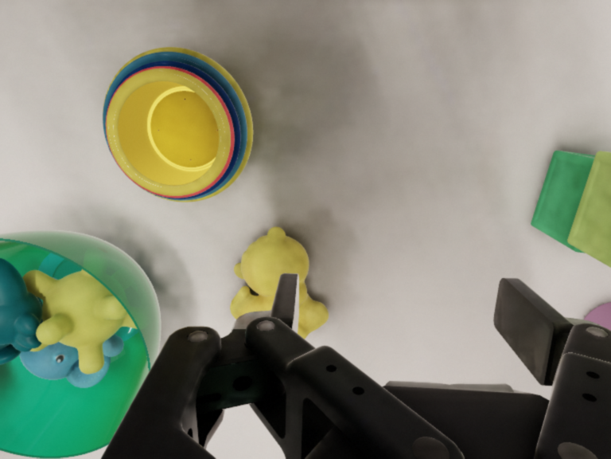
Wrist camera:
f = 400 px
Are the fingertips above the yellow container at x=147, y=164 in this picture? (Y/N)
N
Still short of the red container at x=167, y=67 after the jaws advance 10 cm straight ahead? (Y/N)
N
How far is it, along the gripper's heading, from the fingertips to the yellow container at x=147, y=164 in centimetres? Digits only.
7.5
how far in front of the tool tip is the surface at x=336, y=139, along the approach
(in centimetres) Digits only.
12.4
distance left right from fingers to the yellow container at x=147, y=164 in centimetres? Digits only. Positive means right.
-13.0
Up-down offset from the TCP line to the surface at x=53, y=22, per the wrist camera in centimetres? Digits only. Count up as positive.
12.2
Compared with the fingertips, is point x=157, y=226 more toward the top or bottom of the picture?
top
